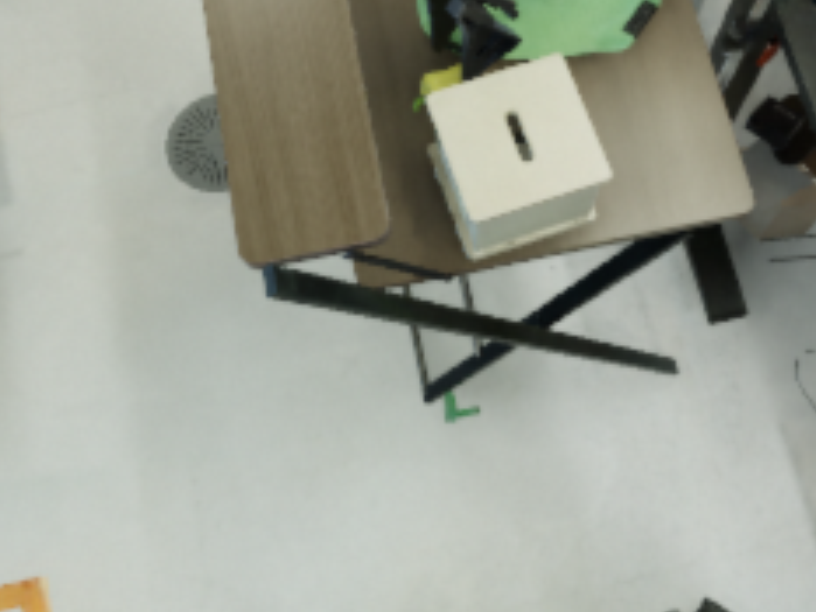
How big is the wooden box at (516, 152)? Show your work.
True size: about 18.2 cm
Endpoints: (490, 73), (545, 237)
Size in the image = sqrt((545 - 490)^2 + (237 - 73)^2) = 173 px
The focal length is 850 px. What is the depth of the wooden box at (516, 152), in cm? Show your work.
Depth = focal length * true size / size in the image = 850 * 18.2 / 173 = 89.4 cm
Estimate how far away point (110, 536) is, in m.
1.576
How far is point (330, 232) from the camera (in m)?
0.813
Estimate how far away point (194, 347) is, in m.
1.661
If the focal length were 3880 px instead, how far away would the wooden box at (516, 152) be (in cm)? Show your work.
Depth = focal length * true size / size in the image = 3880 * 18.2 / 173 = 408.2 cm
